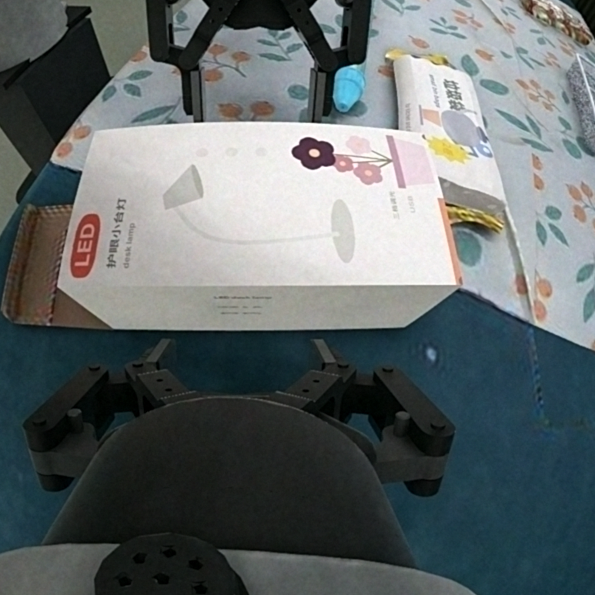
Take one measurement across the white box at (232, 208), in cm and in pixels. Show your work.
True size ≈ 12.2 cm
Endpoints: (232, 122), (232, 330)
Size in the image = 330 − 122 = 208 px
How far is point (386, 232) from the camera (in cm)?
17.7
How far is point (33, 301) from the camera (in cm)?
24.8
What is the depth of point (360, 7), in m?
0.181
